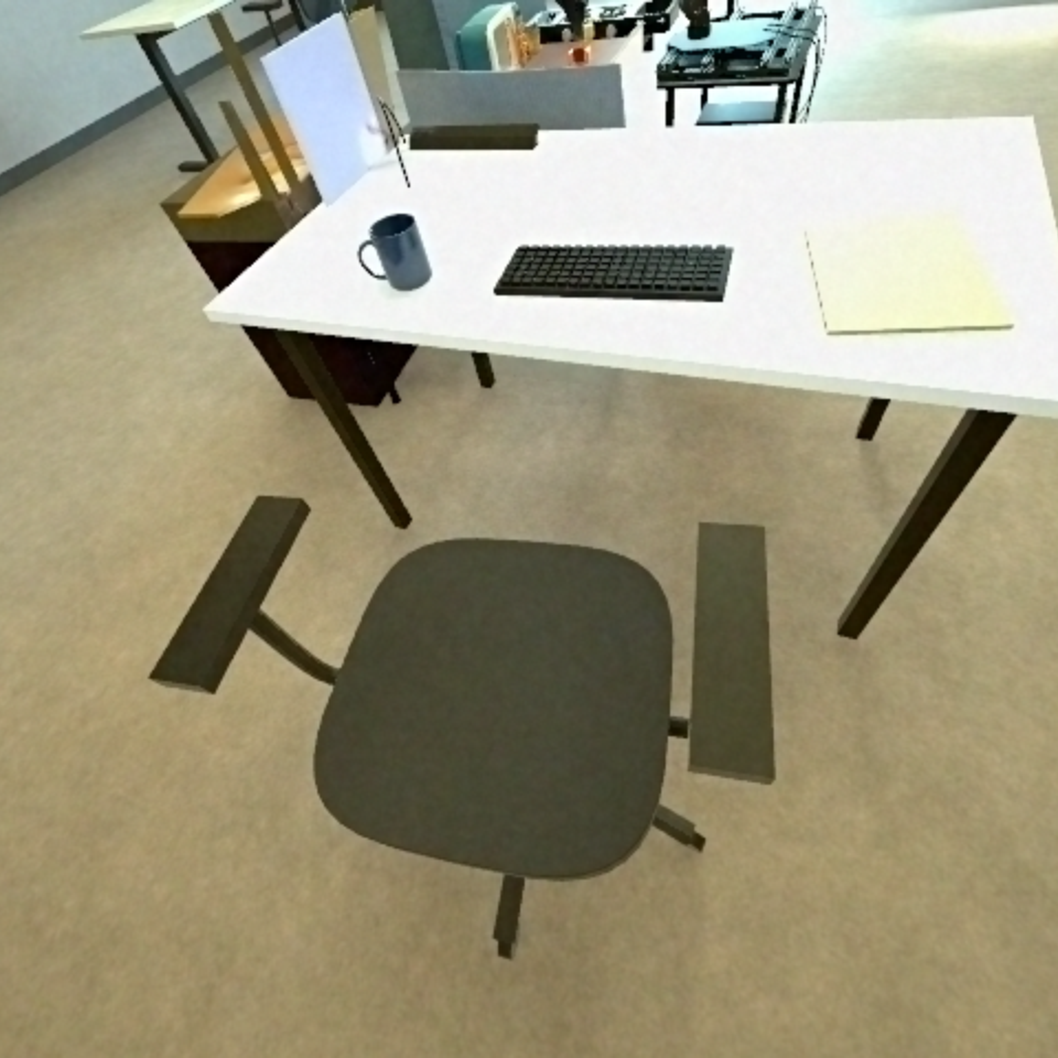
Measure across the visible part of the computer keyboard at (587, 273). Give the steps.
Actual size ≈ 35.1 cm
Edge pixels: (503, 273), (729, 273)
Apparent size = 729 - 503 = 226 px
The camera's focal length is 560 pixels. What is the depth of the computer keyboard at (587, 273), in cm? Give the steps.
Distance from the camera = focal length × actual size / apparent size = 560 × 35.1 / 226 = 87.0 cm
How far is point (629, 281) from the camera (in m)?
0.853
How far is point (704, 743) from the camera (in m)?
0.488
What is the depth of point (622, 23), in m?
1.662
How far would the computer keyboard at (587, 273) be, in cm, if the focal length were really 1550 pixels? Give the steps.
Distance from the camera = focal length × actual size / apparent size = 1550 × 35.1 / 226 = 240.7 cm
